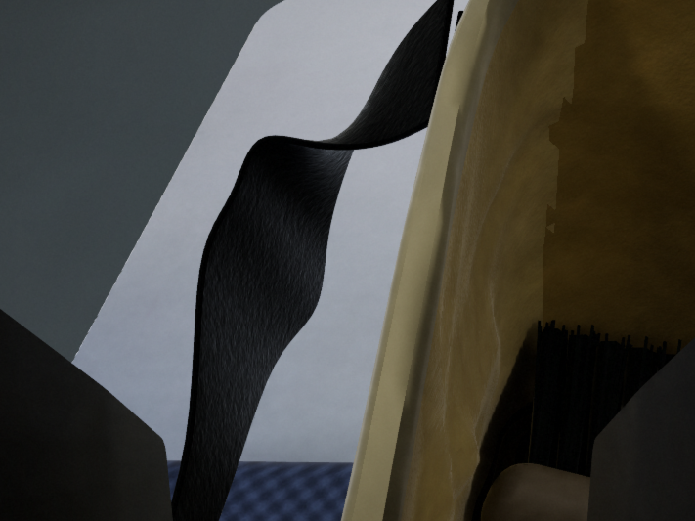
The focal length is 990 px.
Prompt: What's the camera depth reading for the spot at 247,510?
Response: Approximately 0.27 m.

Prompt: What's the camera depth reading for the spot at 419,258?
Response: Approximately 0.11 m.

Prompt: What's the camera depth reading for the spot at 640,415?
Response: Approximately 0.07 m.

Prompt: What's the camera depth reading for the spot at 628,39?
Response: Approximately 0.20 m.

